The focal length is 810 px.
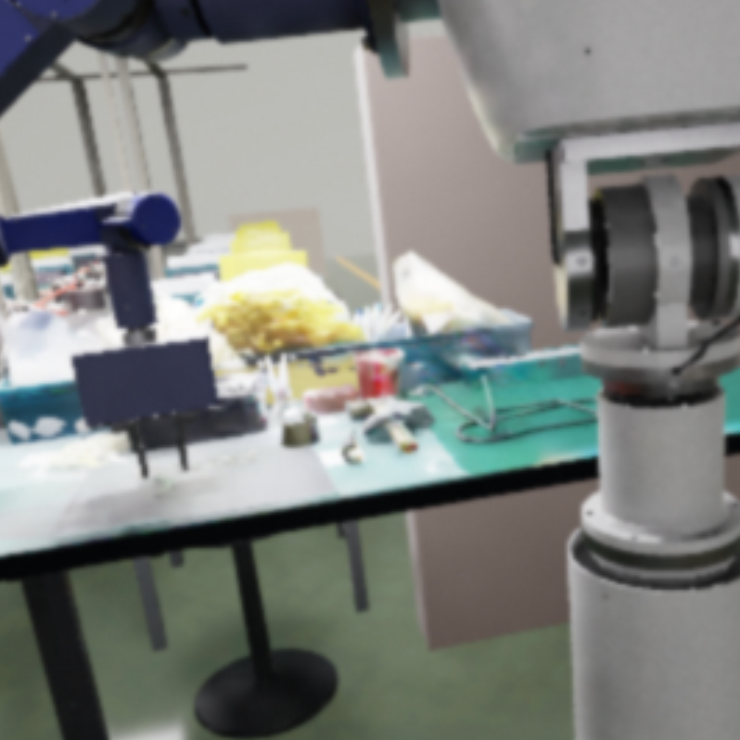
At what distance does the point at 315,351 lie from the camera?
4.326 ft

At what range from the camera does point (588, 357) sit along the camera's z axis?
0.62 m

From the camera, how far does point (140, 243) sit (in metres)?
0.89

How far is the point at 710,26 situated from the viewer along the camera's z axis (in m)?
0.51

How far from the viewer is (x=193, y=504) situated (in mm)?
931

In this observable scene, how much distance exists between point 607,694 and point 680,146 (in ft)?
1.43

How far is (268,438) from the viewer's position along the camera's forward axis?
3.814 ft

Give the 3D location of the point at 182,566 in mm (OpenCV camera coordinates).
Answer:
(-609, 656, 2708)

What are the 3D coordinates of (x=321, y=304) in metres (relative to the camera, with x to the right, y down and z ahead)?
(-0.073, -0.100, 1.329)

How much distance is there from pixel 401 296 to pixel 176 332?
0.41 m

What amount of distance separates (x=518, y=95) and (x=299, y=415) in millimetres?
635

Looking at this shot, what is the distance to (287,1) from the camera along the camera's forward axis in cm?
60.7

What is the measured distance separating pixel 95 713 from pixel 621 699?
1.18 metres

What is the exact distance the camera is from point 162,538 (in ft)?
2.89

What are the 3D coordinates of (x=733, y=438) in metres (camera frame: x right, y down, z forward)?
(0.447, 0.085, 0.955)

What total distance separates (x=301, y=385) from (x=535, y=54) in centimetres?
85.5

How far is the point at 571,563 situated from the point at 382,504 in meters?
0.29

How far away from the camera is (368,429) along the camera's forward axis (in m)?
1.08
